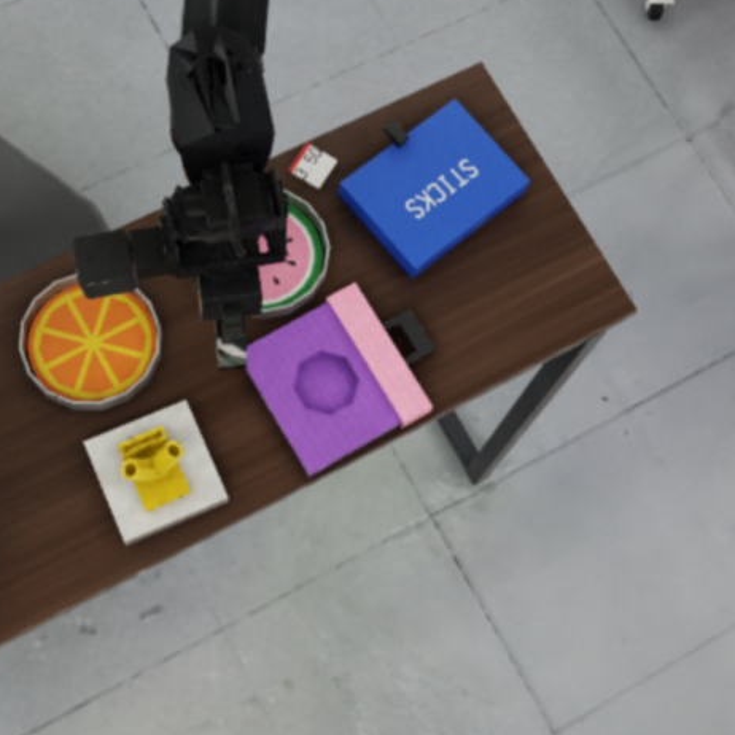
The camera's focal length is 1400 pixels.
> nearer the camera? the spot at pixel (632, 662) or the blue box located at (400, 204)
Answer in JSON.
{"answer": "blue box located at (400, 204)"}
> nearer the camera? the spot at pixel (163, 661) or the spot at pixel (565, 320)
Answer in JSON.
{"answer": "spot at pixel (565, 320)"}
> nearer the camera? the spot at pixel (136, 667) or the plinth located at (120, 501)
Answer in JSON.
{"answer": "plinth located at (120, 501)"}
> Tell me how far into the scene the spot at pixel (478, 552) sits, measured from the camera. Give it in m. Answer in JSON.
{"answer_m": 2.34}
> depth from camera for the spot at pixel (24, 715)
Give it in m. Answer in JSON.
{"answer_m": 2.21}
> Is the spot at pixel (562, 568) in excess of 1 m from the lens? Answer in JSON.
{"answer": true}
